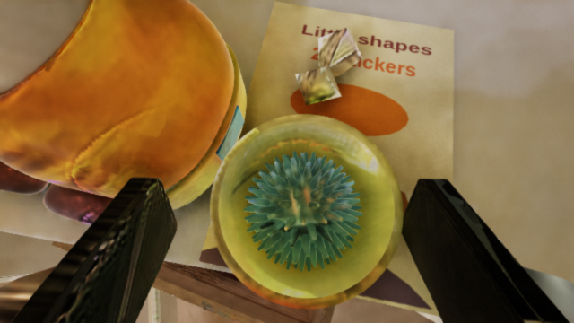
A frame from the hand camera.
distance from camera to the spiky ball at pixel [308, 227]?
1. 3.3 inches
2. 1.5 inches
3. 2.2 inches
1. 3.3 inches
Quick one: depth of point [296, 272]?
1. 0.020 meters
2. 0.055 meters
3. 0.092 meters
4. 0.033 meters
3. 0.092 meters
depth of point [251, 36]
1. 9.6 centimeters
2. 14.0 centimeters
2. 14.0 centimeters
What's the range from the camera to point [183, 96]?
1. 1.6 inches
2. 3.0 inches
2. 3.0 inches
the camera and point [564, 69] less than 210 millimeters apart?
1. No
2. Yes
2. Yes
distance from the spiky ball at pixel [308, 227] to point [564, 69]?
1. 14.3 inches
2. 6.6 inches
2. 6.6 inches
